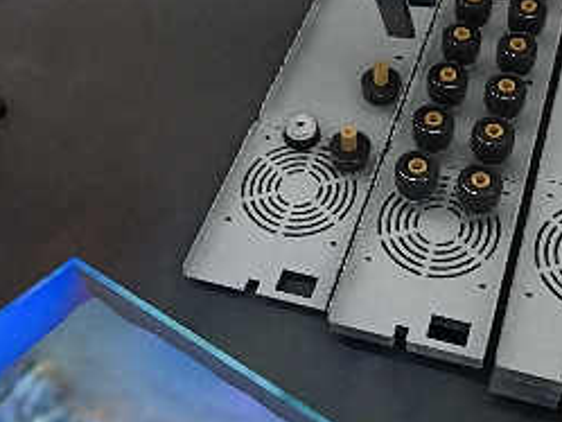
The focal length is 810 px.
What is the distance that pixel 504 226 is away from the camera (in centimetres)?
54.8

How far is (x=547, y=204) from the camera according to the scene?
524 mm

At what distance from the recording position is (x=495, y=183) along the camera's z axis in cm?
53.1

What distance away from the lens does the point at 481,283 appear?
52.5 cm

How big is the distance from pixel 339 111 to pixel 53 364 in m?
0.289

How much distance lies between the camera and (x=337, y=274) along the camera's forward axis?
21.87 inches

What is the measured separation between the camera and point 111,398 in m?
0.472

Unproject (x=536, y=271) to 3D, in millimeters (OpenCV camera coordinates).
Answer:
(161, 38, 496)

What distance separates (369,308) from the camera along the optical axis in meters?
0.525

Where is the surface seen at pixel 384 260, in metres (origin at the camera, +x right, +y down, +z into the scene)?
(0.071, 0.034, 0.544)

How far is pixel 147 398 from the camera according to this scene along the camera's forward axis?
473mm

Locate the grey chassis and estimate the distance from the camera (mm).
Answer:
(332, 19), 707 mm
